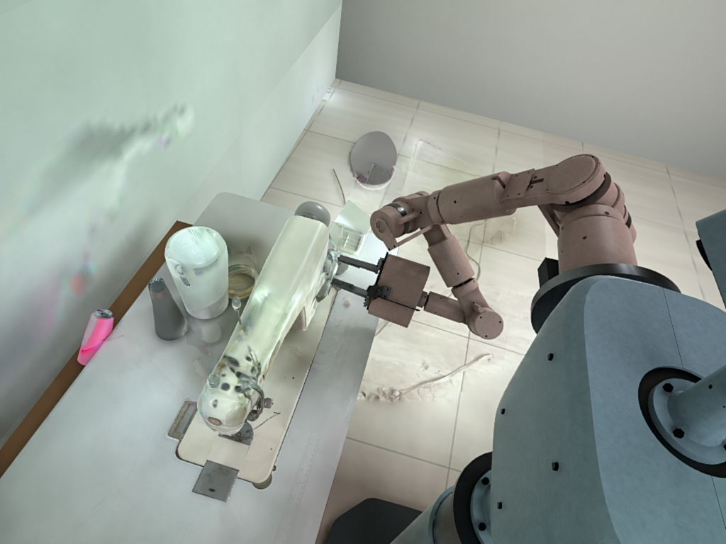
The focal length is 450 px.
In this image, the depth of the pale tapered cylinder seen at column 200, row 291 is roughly 940 mm.
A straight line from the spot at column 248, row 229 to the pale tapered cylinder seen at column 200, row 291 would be 310 mm long.
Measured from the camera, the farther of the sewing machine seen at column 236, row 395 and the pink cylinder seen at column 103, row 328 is the pink cylinder.
